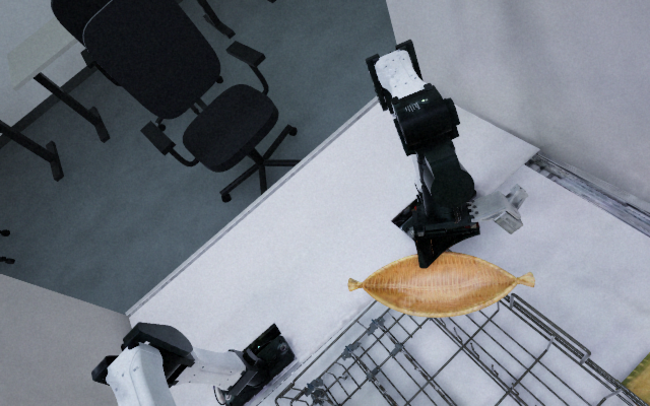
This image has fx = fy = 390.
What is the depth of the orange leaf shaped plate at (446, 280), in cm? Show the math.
True size: about 29.2 cm
Opposite edges: (347, 284), (535, 284)
Size in the image = 535 - 347 = 188 px
Depth = focal length * true size / size in the image = 390 * 29.2 / 188 = 60.6 cm
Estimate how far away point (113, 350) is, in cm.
104.3
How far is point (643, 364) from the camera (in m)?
0.689
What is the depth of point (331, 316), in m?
0.971
